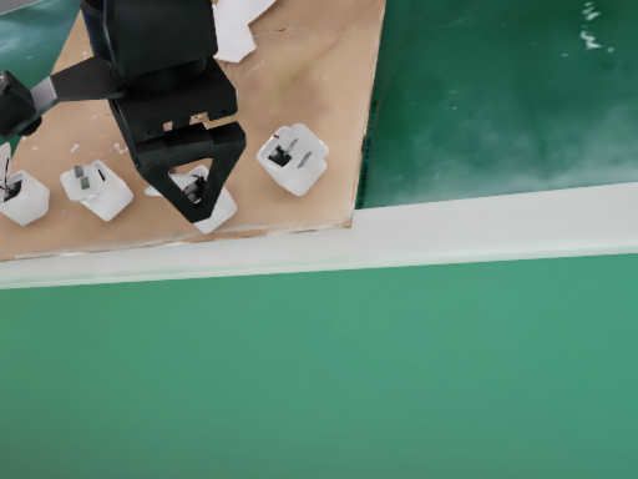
How wide is the white plug housing near (115, 198) where the fingers would close on it? [centimetres] Format: JSON

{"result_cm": 3.3}

